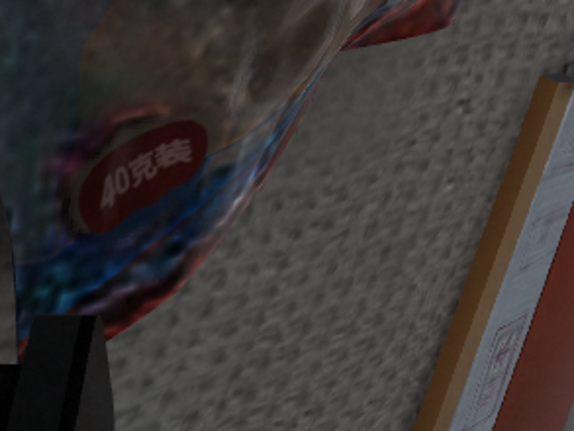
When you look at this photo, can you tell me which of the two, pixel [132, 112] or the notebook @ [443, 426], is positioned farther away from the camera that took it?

the notebook @ [443, 426]

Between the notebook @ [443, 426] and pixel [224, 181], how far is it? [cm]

20.2 cm

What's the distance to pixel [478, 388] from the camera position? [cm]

41.4 cm

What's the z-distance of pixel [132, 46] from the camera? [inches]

7.4 in

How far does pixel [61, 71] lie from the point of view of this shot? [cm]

18.4 cm

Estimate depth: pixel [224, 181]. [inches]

8.8 in

